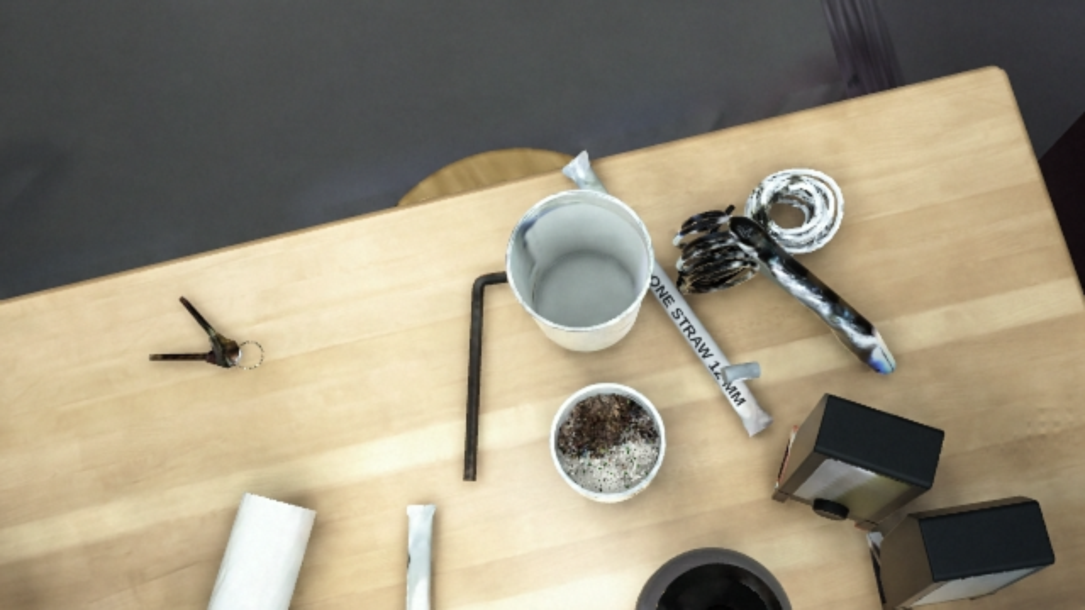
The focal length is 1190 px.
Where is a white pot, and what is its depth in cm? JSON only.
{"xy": [609, 448], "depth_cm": 83.0}
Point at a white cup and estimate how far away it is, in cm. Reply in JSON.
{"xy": [580, 285], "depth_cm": 89.6}
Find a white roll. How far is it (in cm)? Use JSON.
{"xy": [246, 585], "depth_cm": 81.3}
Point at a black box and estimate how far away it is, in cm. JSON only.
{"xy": [860, 480], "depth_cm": 71.6}
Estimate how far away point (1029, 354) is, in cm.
86.3
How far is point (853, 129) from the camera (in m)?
0.91
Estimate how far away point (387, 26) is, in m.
2.05
